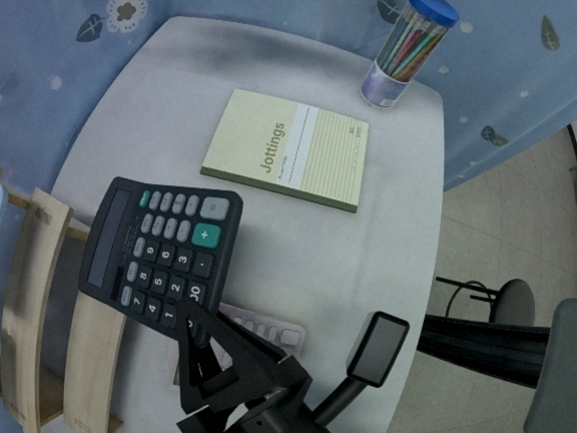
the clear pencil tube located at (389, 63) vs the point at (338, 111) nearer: The clear pencil tube located at (389, 63)
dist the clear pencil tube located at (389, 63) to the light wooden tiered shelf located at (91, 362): 536 mm
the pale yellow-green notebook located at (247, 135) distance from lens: 333 mm
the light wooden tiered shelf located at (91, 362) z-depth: 199 mm
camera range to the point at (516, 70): 285 mm
